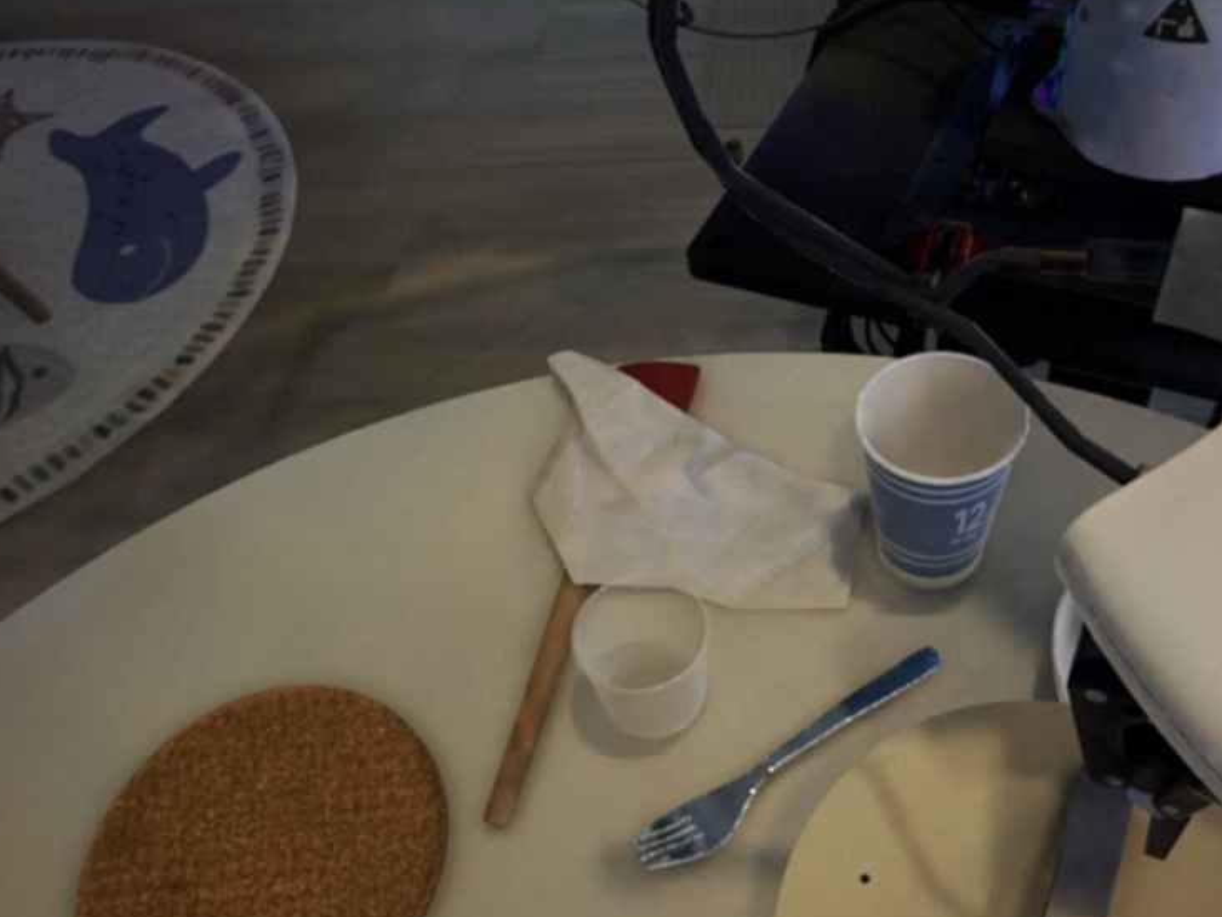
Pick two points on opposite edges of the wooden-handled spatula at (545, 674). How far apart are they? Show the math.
True span ≈ 14.3 cm
Opposite edges: (495, 826), (576, 583)
Span in pixels = √((576 − 495)² + (826 − 583)²) = 256 px
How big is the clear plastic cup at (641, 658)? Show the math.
True span ≈ 8.5 cm
Opposite edges: (641, 573), (641, 736)
Span in pixels = 736 − 573 = 163 px
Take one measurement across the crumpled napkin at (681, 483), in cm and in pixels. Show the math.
True span ≈ 19.8 cm
Opposite edges: (545, 462), (861, 512)
Span in pixels = √((861 − 545)² + (512 − 462)²) = 320 px
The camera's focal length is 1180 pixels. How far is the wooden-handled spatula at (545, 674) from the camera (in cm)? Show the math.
Distance = focal length × true span ÷ span in pixels = 1180 × 14.3 ÷ 256 = 65.9 cm
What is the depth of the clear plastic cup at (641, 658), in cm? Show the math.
Distance = focal length × true span ÷ span in pixels = 1180 × 8.5 ÷ 163 = 61.5 cm
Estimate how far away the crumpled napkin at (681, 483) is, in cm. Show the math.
Distance = focal length × true span ÷ span in pixels = 1180 × 19.8 ÷ 320 = 73.0 cm
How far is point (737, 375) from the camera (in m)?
0.786
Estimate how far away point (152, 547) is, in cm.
73.4
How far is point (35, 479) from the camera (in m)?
1.790
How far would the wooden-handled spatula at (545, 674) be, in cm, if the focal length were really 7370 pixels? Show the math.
Distance = focal length × true span ÷ span in pixels = 7370 × 14.3 ÷ 256 = 411.7 cm
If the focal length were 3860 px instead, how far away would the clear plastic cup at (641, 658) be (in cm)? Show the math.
Distance = focal length × true span ÷ span in pixels = 3860 × 8.5 ÷ 163 = 201.3 cm
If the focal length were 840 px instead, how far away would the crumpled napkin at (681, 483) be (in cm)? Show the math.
Distance = focal length × true span ÷ span in pixels = 840 × 19.8 ÷ 320 = 52.0 cm
